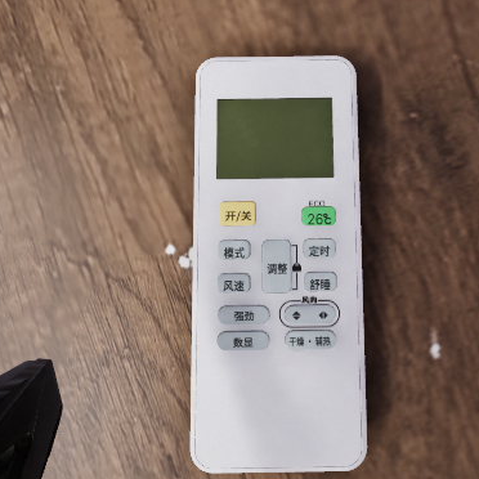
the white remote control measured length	12.9cm.
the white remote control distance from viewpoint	15.4cm.
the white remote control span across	5.3cm.
